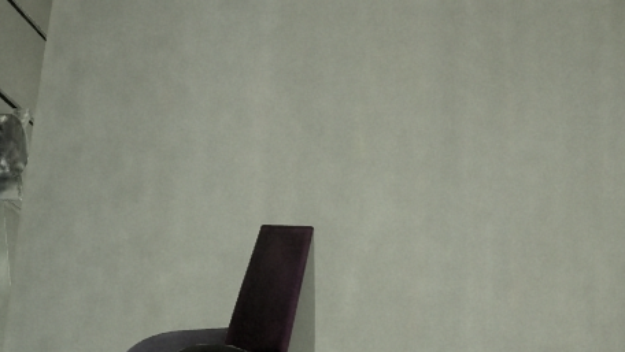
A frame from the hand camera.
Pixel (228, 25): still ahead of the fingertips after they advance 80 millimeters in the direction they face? yes
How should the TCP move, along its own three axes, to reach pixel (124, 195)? 100 millimeters to the left / 33 millimeters down / 109 millimeters forward
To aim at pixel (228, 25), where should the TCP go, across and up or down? 74 millimeters to the left / 4 millimeters up
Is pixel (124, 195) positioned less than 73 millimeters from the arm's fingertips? no
